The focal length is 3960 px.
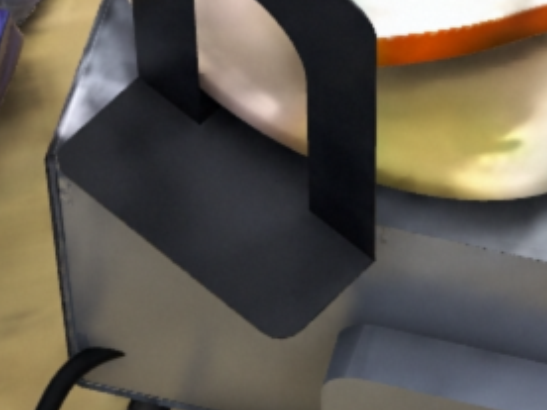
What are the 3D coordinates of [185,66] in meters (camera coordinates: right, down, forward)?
(-0.032, -0.050, 1.438)

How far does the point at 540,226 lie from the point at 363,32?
0.159 metres

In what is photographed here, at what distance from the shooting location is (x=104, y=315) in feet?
5.125

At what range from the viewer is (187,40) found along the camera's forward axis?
1.422 metres

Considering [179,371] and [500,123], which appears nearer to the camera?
[500,123]

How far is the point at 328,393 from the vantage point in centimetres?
151.5

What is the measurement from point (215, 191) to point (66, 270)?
12.4 centimetres

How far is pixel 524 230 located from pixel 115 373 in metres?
0.229

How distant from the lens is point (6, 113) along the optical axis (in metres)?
1.775

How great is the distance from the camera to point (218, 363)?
5.150 ft

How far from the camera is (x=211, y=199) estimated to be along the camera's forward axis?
1.448 meters

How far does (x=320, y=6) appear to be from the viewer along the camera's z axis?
1325 mm

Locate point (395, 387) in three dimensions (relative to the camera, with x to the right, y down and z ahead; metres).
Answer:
(0.046, 0.069, 1.497)

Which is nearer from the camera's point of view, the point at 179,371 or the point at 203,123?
the point at 203,123

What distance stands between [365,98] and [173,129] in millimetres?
136

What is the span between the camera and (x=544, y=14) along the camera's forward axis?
144.7 centimetres

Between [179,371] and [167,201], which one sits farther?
[179,371]

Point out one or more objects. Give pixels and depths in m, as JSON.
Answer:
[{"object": "black stand", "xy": [264, 206], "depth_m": 1.446}]
